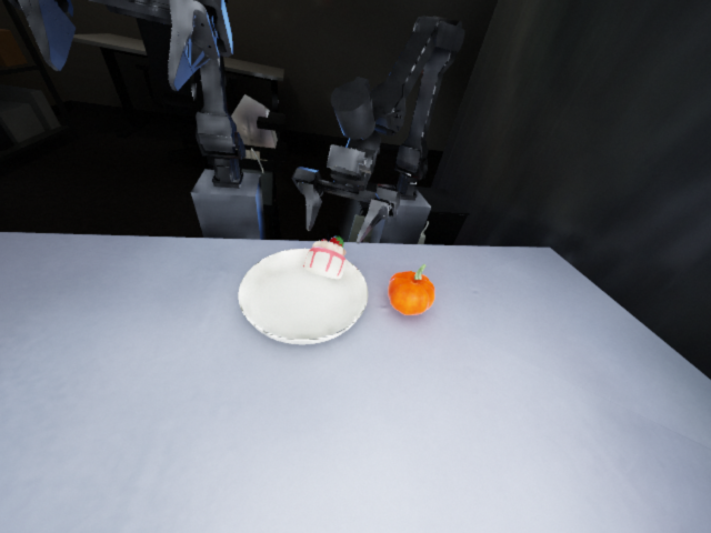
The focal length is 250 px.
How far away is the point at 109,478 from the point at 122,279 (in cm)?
26.9

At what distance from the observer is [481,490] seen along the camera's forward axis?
0.259 m

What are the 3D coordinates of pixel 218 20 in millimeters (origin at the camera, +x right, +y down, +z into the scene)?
(-141, -257, 274)

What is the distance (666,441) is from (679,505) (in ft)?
0.273

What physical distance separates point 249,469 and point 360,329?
0.205 metres

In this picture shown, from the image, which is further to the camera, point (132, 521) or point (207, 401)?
point (207, 401)

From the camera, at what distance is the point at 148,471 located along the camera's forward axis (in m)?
0.244

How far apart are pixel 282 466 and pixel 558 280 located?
0.660 metres

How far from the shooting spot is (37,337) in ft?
1.061

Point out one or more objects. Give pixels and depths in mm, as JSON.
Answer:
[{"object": "orange pumpkin", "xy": [406, 292], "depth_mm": 394}, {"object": "cake", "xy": [323, 258], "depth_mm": 407}, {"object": "plate", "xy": [300, 311], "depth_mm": 398}]

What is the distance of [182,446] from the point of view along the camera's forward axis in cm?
26.0

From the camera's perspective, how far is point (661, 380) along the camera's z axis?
0.395 metres

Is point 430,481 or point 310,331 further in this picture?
point 310,331

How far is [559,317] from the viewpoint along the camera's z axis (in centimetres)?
47.6

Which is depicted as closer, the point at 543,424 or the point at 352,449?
the point at 352,449

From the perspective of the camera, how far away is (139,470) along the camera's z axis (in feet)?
0.800

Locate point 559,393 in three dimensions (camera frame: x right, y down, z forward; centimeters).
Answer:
(30.2, 18.8, 35.3)

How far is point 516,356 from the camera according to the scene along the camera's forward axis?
0.391 metres
